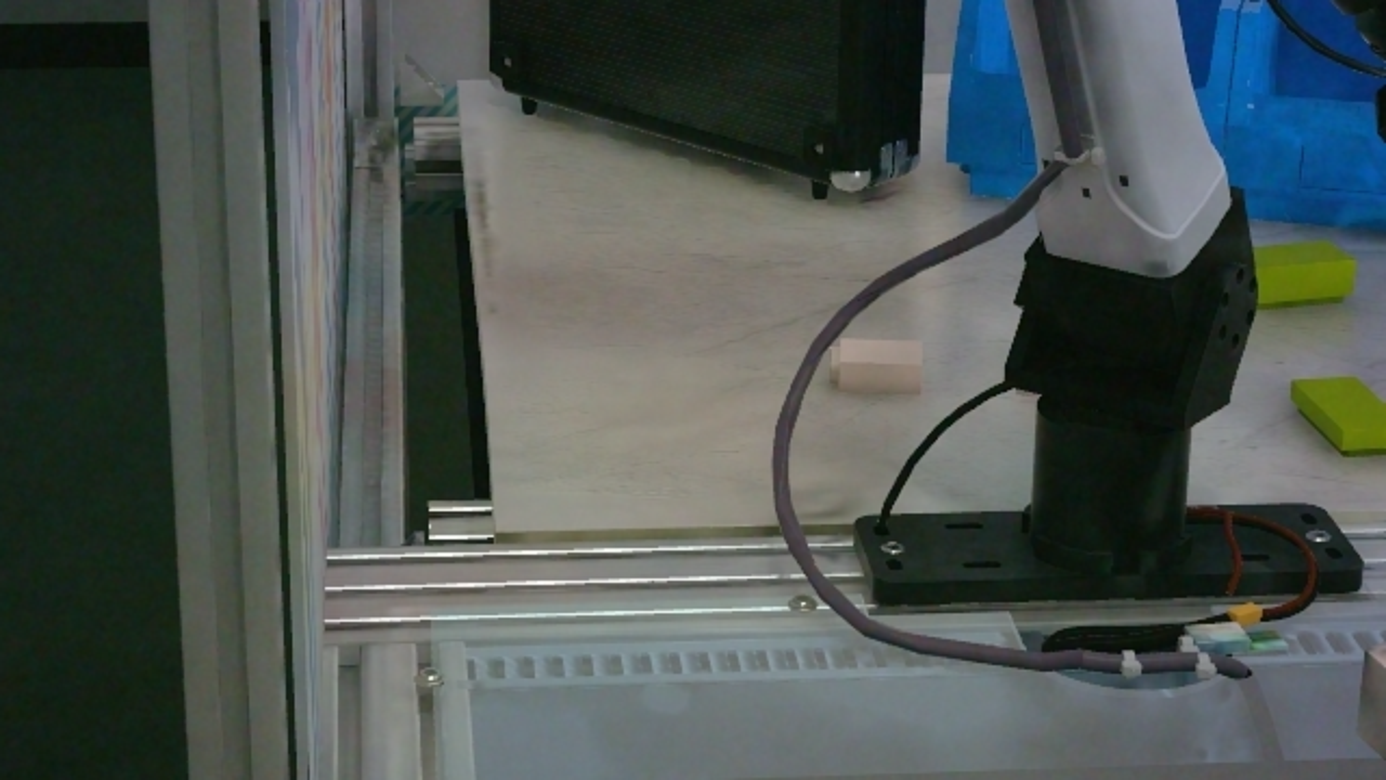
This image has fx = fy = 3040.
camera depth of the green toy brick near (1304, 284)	1.5 m
